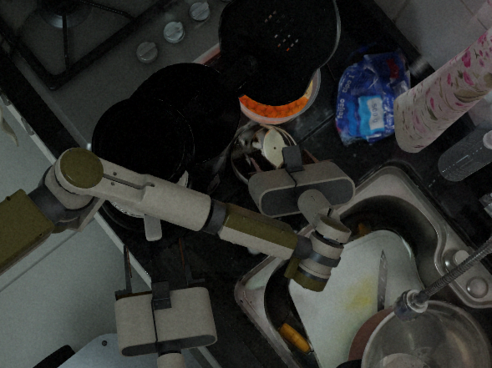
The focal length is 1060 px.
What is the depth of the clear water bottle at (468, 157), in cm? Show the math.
Actual size ~ 5.9 cm
Opposite edges: (458, 141), (476, 170)
Size in the image = sqrt((476 - 458)**2 + (170 - 141)**2) = 34 px
Depth = focal length * actual size / size in the image = 1060 * 5.9 / 34 = 183.9 cm
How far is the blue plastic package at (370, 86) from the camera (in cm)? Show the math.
Actual size ~ 16.0 cm
Opposite edges: (366, 54), (377, 140)
Size in the image = sqrt((377 - 366)**2 + (140 - 54)**2) = 87 px
Depth = focal length * actual size / size in the image = 1060 * 16.0 / 87 = 194.9 cm
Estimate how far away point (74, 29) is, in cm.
195.0
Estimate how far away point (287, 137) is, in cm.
188.4
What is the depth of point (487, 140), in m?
1.703
